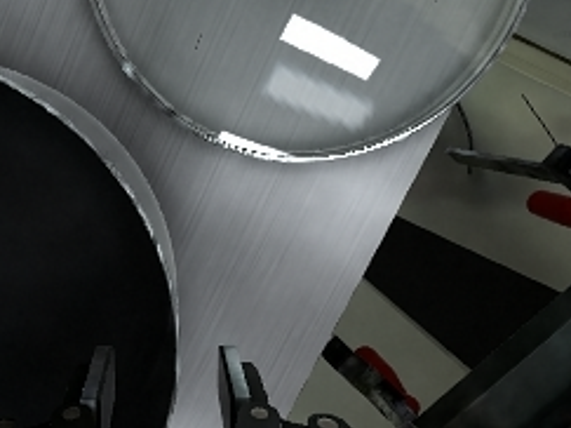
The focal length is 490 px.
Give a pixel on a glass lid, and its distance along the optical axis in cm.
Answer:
[262, 27], 24.9 cm

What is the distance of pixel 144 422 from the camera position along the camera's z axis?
0.238 m

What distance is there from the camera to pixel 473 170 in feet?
4.468

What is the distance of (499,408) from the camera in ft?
1.114

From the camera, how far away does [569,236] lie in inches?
57.65

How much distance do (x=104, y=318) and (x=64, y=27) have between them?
0.175 m

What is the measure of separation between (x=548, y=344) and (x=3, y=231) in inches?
12.79

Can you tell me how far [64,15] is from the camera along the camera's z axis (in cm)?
24.8

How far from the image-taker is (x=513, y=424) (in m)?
0.344

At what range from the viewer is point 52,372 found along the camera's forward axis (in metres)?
0.289

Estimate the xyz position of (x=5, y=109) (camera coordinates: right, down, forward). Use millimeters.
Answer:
(-159, -59, 244)

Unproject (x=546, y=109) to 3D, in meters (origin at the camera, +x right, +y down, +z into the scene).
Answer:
(0.581, -0.261, 1.369)

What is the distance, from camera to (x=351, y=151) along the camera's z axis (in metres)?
0.293
